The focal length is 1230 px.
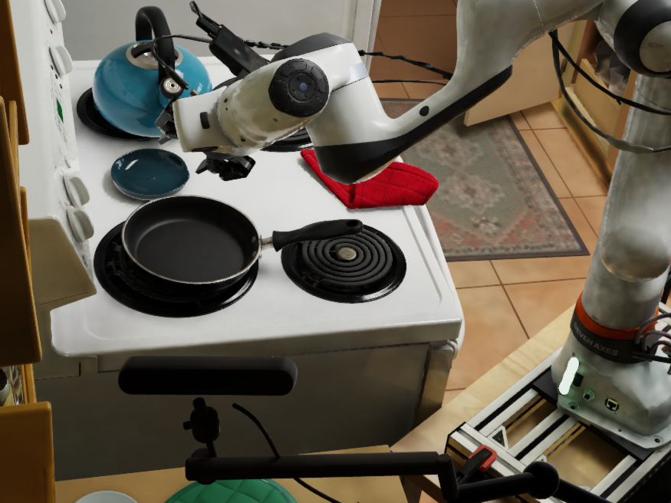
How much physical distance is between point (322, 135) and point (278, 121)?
0.294 ft

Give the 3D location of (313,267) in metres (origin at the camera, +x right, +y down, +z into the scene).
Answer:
(-0.034, 0.024, 1.867)

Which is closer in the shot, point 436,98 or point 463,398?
point 436,98

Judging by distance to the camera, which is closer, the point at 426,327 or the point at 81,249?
the point at 81,249

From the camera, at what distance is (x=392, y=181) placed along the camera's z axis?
2.012 meters

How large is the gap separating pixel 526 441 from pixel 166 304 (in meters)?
0.568

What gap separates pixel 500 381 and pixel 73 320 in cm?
69.0

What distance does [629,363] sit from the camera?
1.819 meters

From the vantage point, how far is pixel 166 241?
1.869m

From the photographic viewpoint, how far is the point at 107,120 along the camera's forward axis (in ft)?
6.797

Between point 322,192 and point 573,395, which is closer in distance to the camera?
point 573,395

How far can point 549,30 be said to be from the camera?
1.471m

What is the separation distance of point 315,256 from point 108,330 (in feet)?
1.196

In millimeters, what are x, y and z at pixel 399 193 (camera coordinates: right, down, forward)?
(105, -94, 2004)

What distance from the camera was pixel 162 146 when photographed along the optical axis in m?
2.084

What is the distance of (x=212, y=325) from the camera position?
176.3 cm

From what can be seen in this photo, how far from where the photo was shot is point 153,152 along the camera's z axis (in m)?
2.039
